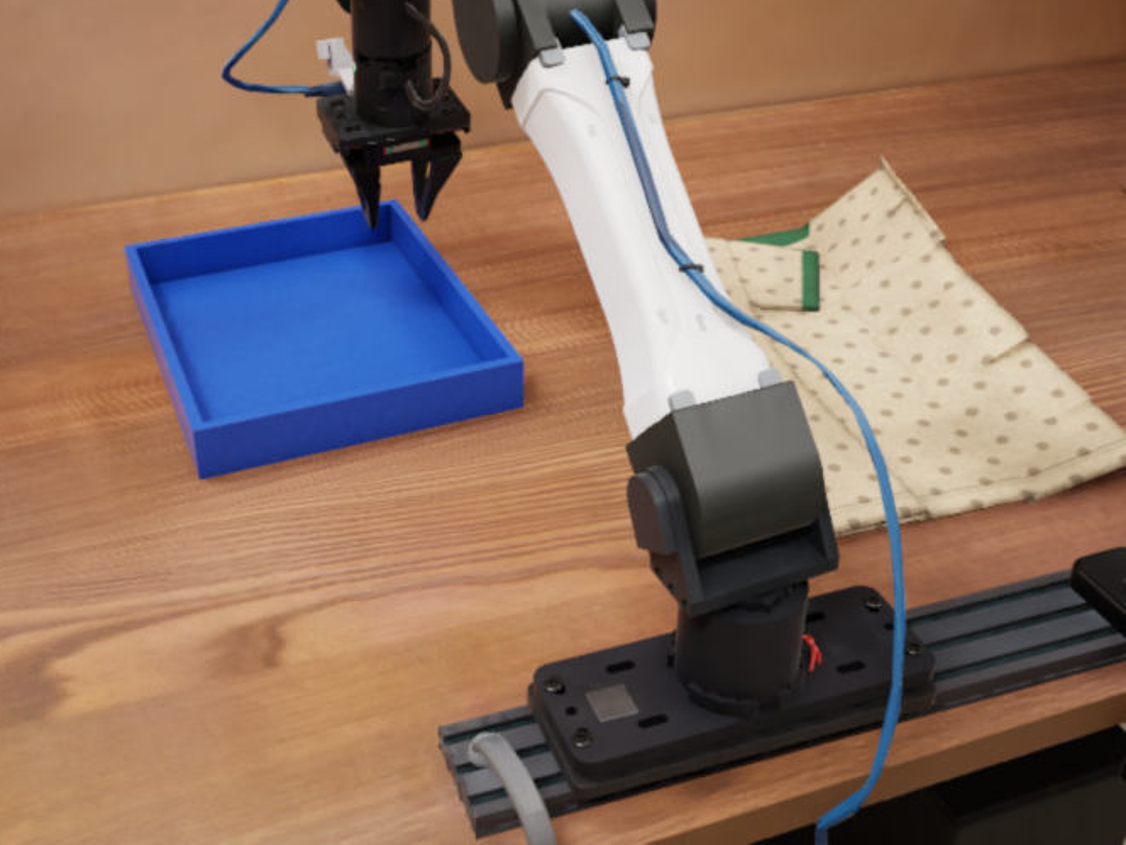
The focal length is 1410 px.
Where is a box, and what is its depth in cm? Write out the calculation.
Position in the image: (256, 302)
Edge pixels: (157, 364), (470, 293)
Size in the image = √((470 - 157)² + (364 - 293)²) = 321 px
Physical size ≈ 23.6 cm
Distance = focal length × physical size / size in the image = 1410 × 23.6 / 321 = 103.7 cm
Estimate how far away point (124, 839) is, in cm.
67.9
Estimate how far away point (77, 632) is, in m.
0.804
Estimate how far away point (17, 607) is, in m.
0.823
